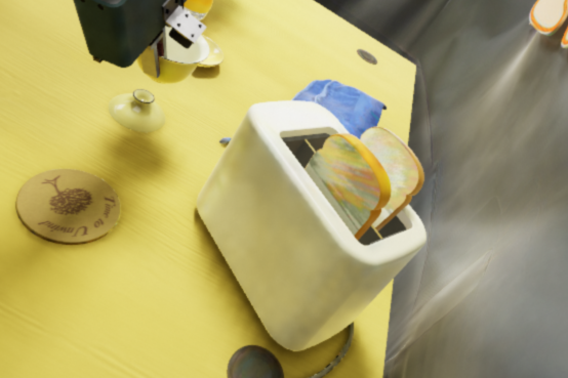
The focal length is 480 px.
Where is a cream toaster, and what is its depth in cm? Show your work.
Location: (306, 278)
Edge pixels: (230, 139), (369, 305)
Apparent size = sqrt((369 - 230)**2 + (305 - 139)**2) = 217 px
Real size ~ 21.9 cm
Distance from the camera = focal length * real size / apparent size = 480 * 21.9 / 217 = 48.4 cm
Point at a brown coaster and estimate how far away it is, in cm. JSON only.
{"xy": [76, 193], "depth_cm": 50.9}
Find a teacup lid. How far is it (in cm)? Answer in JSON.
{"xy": [126, 106], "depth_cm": 62.8}
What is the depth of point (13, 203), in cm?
47.2
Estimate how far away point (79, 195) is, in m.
0.509
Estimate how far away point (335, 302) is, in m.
0.444
